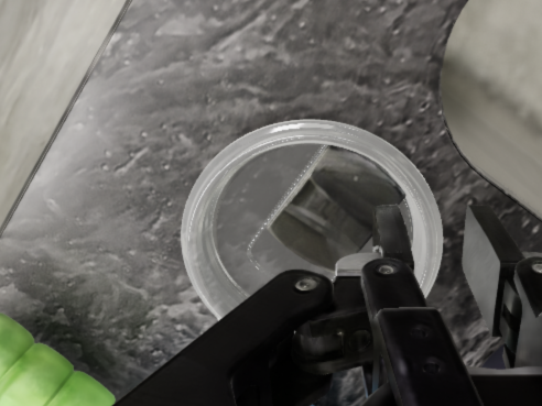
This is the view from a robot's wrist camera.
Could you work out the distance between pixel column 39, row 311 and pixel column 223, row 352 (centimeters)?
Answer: 15.4 centimeters
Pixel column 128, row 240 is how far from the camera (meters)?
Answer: 0.214 meters
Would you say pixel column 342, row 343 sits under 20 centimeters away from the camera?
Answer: yes
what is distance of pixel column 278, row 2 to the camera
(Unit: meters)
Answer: 0.176 meters
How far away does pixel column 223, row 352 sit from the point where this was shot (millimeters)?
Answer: 101 millimeters
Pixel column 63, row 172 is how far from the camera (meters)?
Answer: 0.206 meters
